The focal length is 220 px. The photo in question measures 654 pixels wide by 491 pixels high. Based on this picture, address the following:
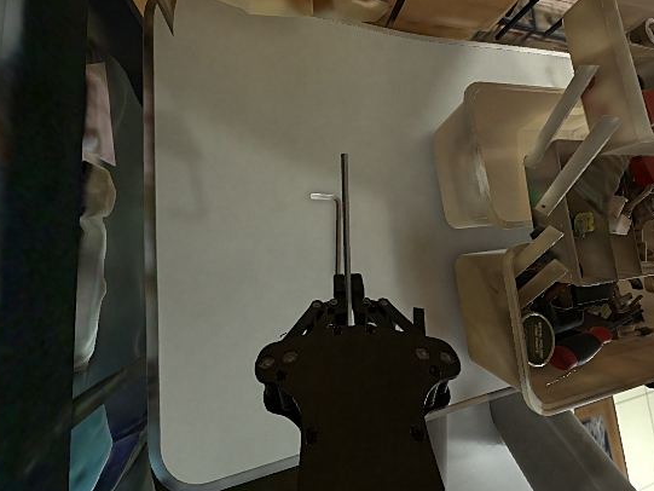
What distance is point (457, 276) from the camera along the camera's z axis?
13.10 inches

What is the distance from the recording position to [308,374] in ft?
0.326

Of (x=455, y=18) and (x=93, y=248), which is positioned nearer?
(x=93, y=248)

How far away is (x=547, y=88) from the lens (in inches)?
11.03

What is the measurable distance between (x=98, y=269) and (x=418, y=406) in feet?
1.087

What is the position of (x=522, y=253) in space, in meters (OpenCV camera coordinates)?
(0.222, 0.006, 0.247)

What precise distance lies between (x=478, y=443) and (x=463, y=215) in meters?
0.650

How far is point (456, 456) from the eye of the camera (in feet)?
1.930

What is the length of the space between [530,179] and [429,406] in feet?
0.898

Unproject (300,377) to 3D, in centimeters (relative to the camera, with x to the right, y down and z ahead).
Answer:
(-1.0, 5.4, 9.8)

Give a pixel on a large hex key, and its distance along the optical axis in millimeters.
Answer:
[339,219], 294 millimeters

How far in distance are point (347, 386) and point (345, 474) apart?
25 millimetres

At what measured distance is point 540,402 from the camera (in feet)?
0.817

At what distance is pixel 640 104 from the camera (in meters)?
0.155

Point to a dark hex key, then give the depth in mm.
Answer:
(346, 259), 156 mm

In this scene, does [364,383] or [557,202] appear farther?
[557,202]

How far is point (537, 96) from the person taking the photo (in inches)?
11.24

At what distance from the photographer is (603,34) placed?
16.8 centimetres

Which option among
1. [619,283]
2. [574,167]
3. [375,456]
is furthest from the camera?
[619,283]
